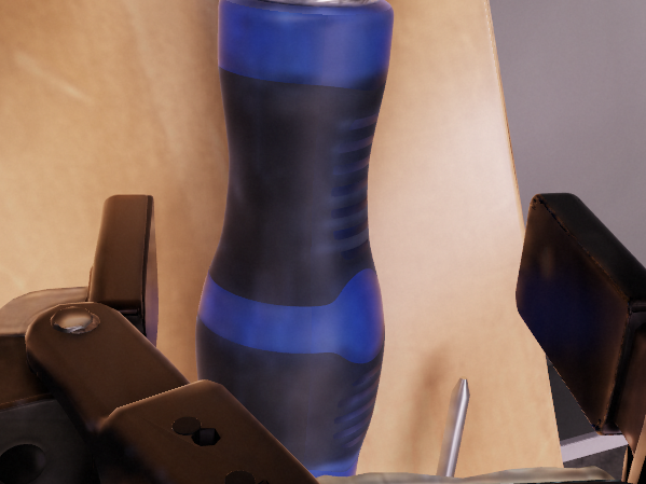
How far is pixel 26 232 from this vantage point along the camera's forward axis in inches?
8.49

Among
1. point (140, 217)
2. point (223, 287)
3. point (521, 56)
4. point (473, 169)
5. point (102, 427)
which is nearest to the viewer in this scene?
point (102, 427)

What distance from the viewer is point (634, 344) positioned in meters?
0.130

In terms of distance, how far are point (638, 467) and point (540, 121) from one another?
360 millimetres

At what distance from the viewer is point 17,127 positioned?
0.205m

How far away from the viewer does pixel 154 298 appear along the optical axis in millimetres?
147

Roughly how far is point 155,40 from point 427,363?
0.342ft

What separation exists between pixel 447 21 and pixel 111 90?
7.2 centimetres

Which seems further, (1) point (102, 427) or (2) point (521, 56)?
(2) point (521, 56)

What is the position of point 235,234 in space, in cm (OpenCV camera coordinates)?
(-1.7, -0.2, 19.6)

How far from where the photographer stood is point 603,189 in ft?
1.543

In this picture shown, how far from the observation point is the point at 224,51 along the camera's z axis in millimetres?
183

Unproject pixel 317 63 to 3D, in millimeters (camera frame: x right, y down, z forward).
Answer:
(-1, -32, 176)

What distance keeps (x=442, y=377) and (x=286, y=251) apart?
0.075 metres

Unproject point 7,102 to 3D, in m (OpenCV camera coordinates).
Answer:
(-0.066, -0.029, 0.203)

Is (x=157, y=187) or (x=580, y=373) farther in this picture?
(x=157, y=187)

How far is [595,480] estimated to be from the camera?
10.0cm

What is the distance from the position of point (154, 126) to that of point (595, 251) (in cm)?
10.5

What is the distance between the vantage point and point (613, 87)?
0.448 metres

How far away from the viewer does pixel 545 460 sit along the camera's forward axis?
10.43 inches

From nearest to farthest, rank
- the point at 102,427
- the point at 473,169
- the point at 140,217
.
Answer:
the point at 102,427 → the point at 140,217 → the point at 473,169

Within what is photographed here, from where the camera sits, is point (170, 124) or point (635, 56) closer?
point (170, 124)

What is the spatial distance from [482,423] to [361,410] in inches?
2.34
